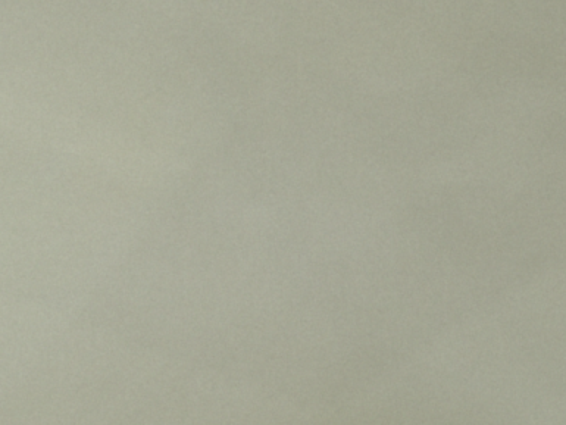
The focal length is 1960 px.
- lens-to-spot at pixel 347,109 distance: 19 inches
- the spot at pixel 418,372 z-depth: 18 inches
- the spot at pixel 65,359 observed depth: 17 inches
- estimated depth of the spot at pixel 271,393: 18 inches
